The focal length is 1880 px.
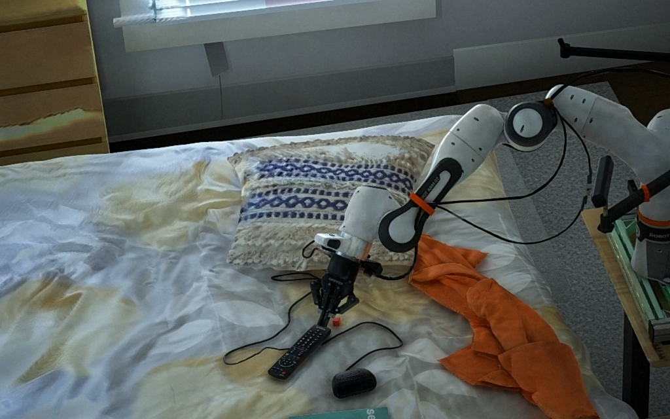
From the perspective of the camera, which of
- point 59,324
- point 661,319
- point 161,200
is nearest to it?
point 661,319

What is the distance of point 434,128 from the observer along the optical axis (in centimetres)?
538.4

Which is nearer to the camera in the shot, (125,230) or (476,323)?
(476,323)

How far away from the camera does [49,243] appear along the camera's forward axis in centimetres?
500.2

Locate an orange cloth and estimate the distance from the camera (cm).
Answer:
(549, 382), 430.9 cm

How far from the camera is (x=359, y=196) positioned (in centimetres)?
445.4

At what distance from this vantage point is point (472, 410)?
170.91 inches

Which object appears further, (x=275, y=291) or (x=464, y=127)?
(x=275, y=291)

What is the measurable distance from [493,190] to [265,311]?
2.621 feet

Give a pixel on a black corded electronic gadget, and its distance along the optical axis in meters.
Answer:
(346,389), 4.413 meters

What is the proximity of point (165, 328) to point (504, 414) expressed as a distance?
0.919m

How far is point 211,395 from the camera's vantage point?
4.481 meters

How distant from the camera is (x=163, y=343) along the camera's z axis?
4.652 metres

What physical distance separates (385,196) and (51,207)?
1138 mm

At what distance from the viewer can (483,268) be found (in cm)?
481.2

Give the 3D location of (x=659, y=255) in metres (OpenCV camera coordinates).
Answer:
(0.785, 0.111, 4.536)

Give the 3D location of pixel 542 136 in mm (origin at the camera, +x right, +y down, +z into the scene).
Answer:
(485, -170, 4383)

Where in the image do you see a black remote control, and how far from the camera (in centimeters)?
(313, 337), 459.8 centimeters

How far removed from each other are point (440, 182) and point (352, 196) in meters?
0.222

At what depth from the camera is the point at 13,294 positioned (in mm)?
4816
